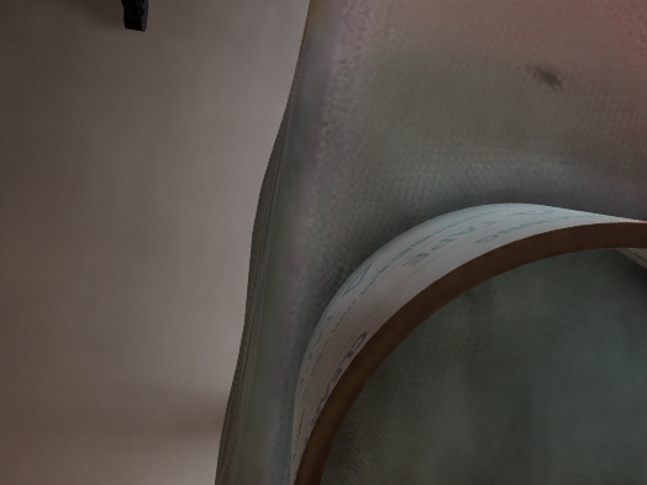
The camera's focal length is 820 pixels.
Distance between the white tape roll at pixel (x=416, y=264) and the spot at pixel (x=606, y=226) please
Estimated: 2.6 centimetres.
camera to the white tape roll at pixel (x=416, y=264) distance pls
About 11.0 centimetres.
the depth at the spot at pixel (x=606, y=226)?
That's 9.3 centimetres.
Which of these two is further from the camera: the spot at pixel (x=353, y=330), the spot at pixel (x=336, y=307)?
Probably the spot at pixel (x=336, y=307).
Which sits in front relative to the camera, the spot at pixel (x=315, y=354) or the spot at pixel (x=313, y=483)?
The spot at pixel (x=313, y=483) sits closer.
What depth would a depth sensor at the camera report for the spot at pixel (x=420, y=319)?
The depth is 9.3 centimetres.
